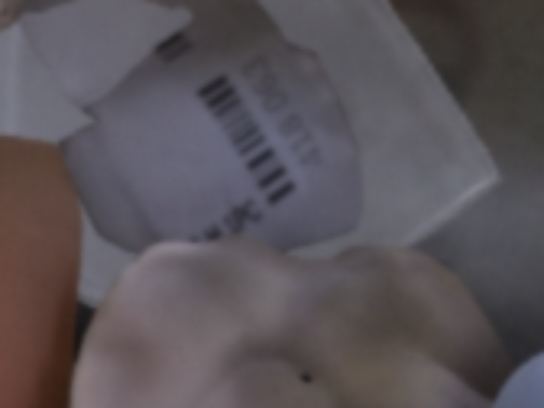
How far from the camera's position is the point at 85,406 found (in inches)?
6.90

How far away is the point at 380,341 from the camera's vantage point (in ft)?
0.605

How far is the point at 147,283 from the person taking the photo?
0.177 meters

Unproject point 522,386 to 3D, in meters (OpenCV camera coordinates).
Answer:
(0.026, 0.019, 0.153)

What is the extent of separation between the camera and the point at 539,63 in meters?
0.215

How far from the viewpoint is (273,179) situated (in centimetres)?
19.7

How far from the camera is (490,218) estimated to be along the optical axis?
0.692 ft

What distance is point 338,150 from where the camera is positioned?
203 mm

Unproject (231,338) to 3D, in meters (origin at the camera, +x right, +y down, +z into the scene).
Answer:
(-0.005, 0.016, 0.178)

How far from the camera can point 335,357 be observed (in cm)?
18.5

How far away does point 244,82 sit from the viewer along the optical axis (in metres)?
0.198
